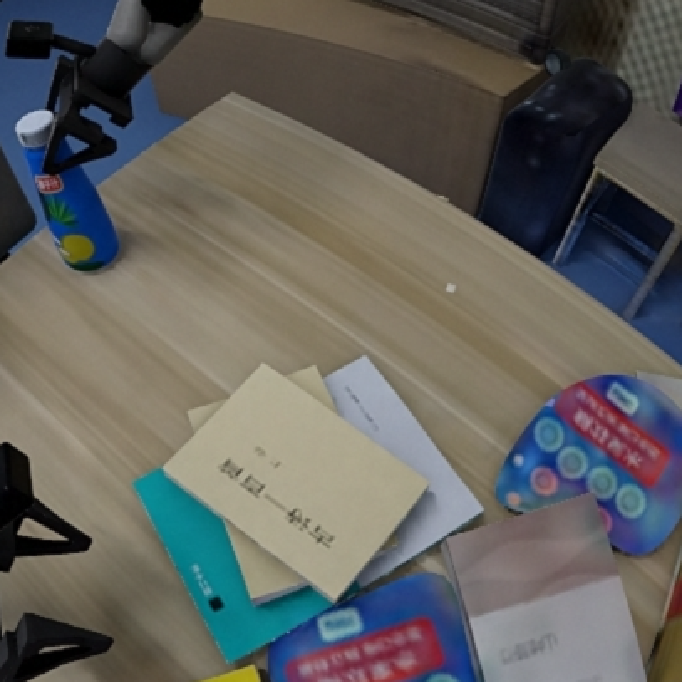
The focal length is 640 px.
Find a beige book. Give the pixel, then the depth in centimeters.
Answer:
(302,451), 55.5 centimeters

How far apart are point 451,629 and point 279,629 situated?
0.153 metres

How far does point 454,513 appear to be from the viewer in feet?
1.873

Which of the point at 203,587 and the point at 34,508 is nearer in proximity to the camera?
the point at 34,508

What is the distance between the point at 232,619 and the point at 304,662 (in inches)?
2.96

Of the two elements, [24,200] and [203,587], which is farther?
[24,200]

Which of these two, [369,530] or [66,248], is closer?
[369,530]

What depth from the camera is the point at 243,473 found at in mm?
541

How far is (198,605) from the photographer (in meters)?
0.514

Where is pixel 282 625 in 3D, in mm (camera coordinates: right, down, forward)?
(-46, 245, 511)

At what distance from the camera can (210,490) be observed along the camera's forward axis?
52.9cm

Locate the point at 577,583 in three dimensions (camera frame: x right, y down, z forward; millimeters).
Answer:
(224, 211, 532)

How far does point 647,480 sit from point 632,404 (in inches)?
3.23

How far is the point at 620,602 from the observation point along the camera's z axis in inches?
20.49

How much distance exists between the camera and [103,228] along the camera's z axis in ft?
2.298

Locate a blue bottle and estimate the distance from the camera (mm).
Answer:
[82, 237], 683 mm

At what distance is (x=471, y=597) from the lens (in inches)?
20.64

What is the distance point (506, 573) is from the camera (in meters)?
0.537

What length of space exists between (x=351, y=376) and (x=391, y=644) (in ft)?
0.878
